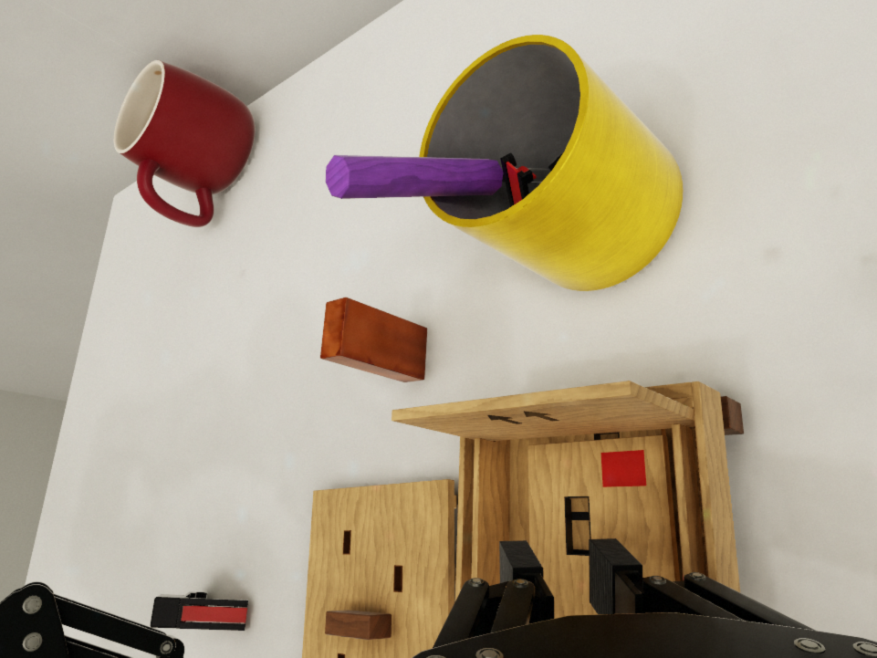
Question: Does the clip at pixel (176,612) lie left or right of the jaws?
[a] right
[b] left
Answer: [b] left

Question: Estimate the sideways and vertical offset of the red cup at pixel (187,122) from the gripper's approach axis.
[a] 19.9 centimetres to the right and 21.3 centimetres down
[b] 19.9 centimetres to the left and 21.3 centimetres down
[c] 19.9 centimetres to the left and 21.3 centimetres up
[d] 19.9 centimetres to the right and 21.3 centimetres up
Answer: [c] 19.9 centimetres to the left and 21.3 centimetres up

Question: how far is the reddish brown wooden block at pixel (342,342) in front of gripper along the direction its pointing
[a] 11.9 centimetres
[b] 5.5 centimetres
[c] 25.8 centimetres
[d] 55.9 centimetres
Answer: [a] 11.9 centimetres

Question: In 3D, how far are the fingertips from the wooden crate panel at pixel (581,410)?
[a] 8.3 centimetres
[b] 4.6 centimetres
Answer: [b] 4.6 centimetres

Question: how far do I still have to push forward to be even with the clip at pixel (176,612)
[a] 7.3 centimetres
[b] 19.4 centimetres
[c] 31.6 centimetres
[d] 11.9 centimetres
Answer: [b] 19.4 centimetres

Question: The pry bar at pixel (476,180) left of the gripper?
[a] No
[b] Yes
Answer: [b] Yes

